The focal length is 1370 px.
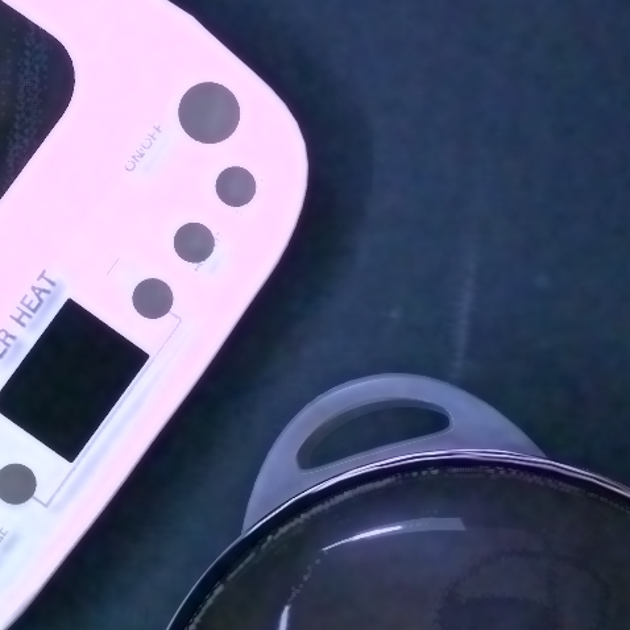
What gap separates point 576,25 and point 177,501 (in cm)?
14.0

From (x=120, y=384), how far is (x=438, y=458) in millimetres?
80

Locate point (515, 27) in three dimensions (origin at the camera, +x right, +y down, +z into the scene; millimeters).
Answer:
(46, -66, 312)

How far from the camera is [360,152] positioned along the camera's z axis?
1.026ft

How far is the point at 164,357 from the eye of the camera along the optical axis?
28.7 cm

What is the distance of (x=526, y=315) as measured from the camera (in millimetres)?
301

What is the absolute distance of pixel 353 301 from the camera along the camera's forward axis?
0.307 metres

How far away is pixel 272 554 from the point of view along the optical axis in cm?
23.3

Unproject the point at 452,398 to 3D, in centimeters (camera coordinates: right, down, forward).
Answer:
(2.5, 1.5, 25.1)

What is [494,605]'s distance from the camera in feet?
0.728

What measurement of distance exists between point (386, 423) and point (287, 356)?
0.027 metres

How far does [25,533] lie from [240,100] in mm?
101

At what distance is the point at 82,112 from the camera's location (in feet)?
0.945

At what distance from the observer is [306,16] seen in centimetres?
32.0

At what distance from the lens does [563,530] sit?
22.5cm

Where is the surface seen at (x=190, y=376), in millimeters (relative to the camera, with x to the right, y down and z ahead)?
(-26, 13, 288)
